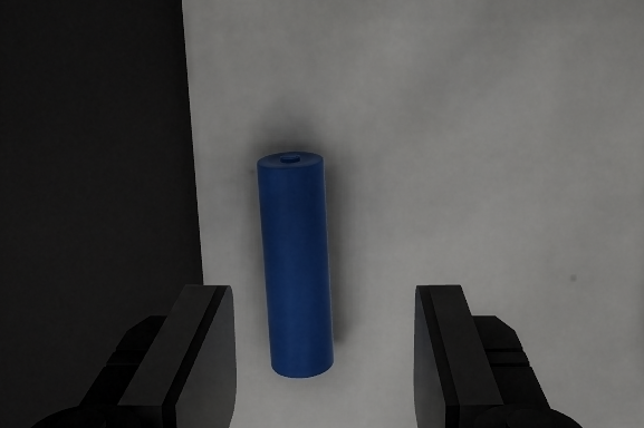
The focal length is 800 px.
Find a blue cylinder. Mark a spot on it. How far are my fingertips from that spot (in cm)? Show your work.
Where the fingertips would meet: pixel (322, 359), depth ≈ 12.3 cm
Blue cylinder: pixel (295, 292), depth ≈ 17.5 cm
Forward = object depth − fingertip depth = 17.5 − 12.3 = 5.2 cm
Right of the fingertips ≈ -0.8 cm
Down from the fingertips ≈ -0.2 cm
Total distance = √(forward² + right² + down²) = √(5.2² + (-0.8)² + (-0.2)²) = 5.3 cm
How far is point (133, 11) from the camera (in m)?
0.181
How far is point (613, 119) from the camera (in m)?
0.182
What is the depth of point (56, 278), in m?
0.197
